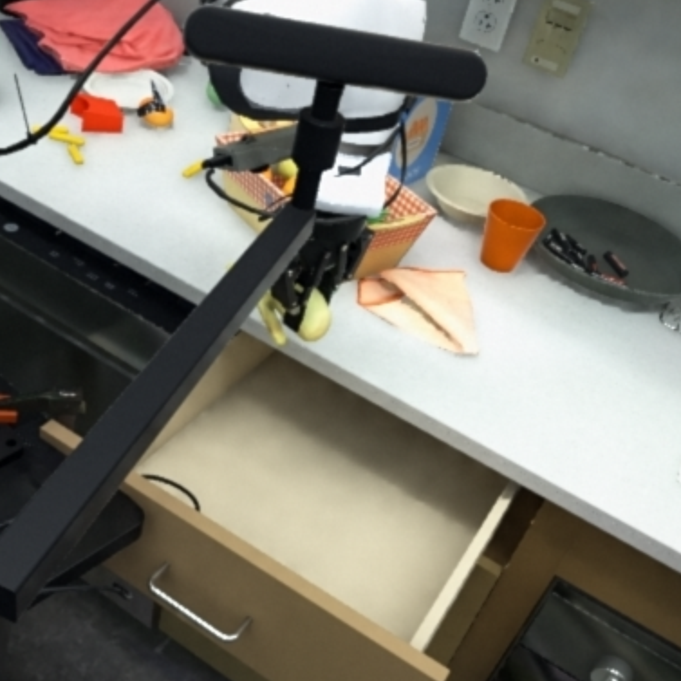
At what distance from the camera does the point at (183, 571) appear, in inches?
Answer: 33.8 inches
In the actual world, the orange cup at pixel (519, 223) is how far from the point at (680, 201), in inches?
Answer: 11.2 inches
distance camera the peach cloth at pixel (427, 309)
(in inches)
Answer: 43.3 inches
